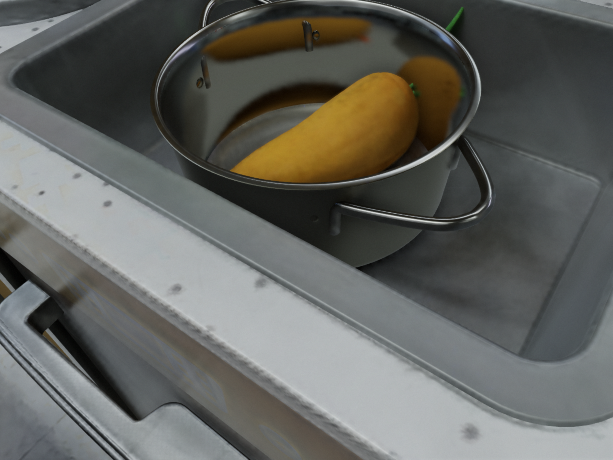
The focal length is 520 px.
Tell me the distance from the viewpoint to pixel (575, 120). Answer: 237 millimeters.
need distance pixel (581, 433) to pixel (514, 211) Answer: 142 millimeters.
Which is nearer in depth, pixel (338, 293) or pixel (107, 102)? Answer: Pixel (338, 293).
Would pixel (514, 211) be more than 200 millimeters from the camera in this shot? Answer: Yes.
From the camera's point of view, which is nearer: pixel (581, 433) or pixel (157, 433)? Answer: Pixel (581, 433).
